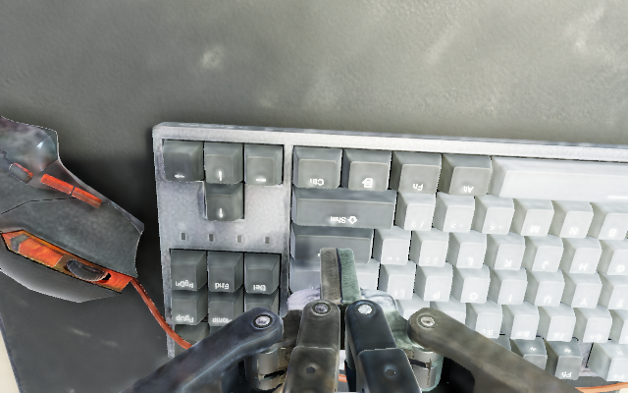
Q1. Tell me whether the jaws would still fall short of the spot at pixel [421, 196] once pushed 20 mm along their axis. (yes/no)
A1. yes

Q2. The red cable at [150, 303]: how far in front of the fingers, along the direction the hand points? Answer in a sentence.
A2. Along where the gripper points, the separation between its tips and the red cable at [150, 303] is 3.7 cm.

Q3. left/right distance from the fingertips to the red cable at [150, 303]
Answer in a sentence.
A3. The horizontal offset in the image from the tool tip to the red cable at [150, 303] is 9.9 cm to the left.

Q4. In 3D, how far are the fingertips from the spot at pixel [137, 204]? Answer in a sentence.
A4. Measured from the fingertips, the spot at pixel [137, 204] is 12.3 cm away.

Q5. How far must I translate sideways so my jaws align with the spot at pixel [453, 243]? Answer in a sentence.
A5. Laterally, the spot at pixel [453, 243] lies away from the gripper tips by 6.1 cm to the right.

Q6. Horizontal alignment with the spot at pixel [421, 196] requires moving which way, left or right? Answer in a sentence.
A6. Horizontally, the spot at pixel [421, 196] is offset from the gripper to the right.

